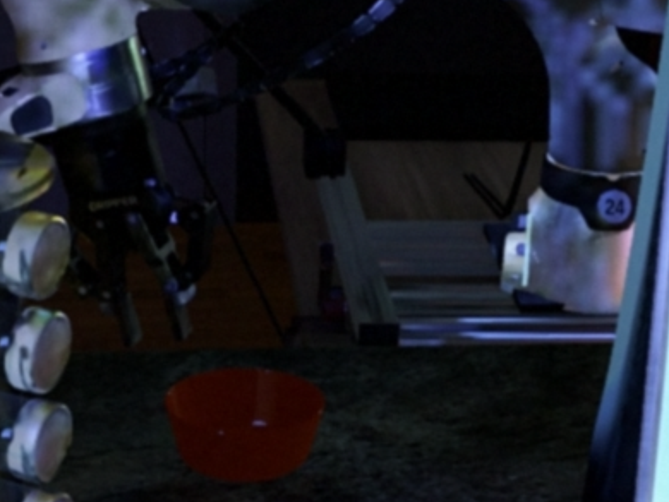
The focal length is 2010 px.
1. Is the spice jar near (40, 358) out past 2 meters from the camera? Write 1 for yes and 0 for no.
0
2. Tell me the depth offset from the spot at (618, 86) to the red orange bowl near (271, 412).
approximately -0.40 meters
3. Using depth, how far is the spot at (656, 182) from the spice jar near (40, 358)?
approximately 0.36 meters
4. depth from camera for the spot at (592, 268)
approximately 2.01 meters
